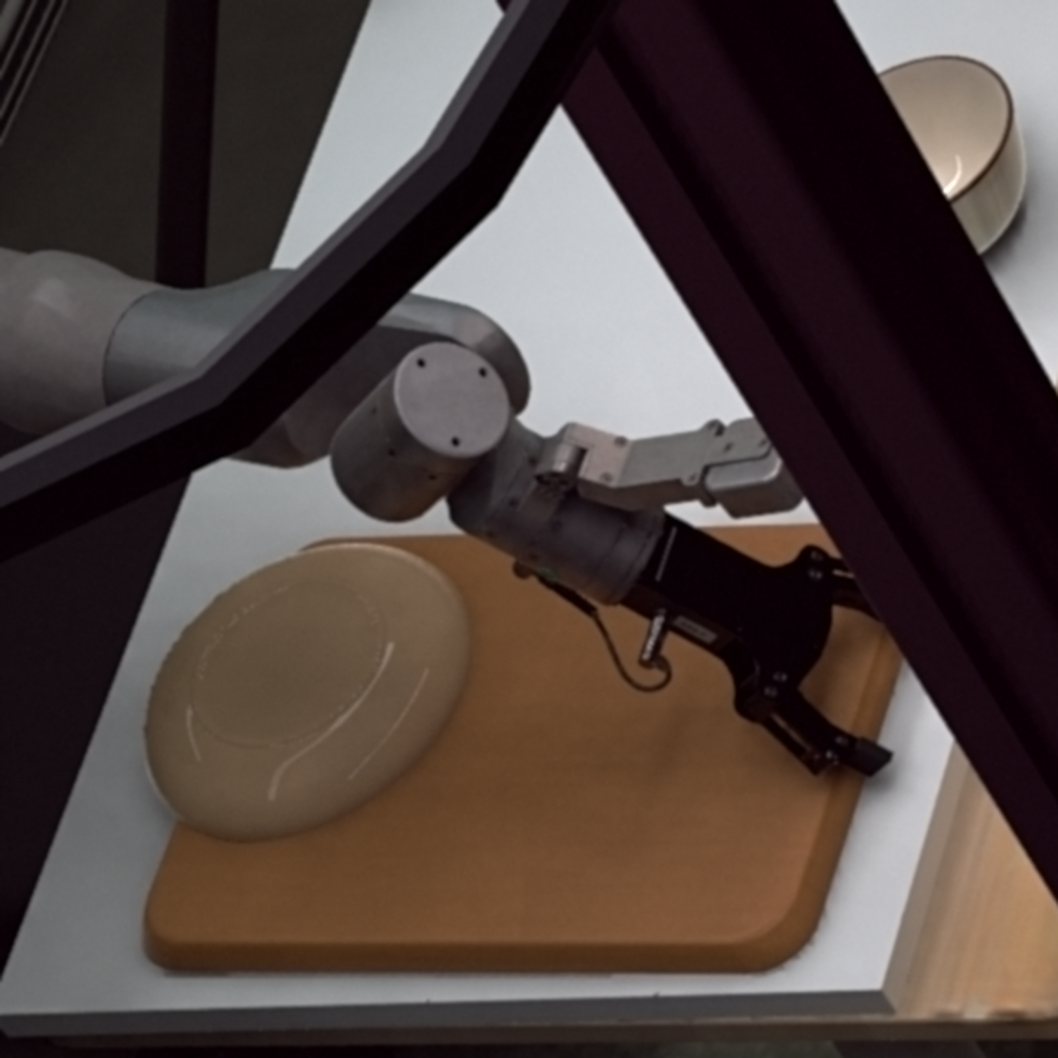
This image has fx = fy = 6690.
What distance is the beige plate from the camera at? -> 330 cm
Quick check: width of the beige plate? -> 18 cm
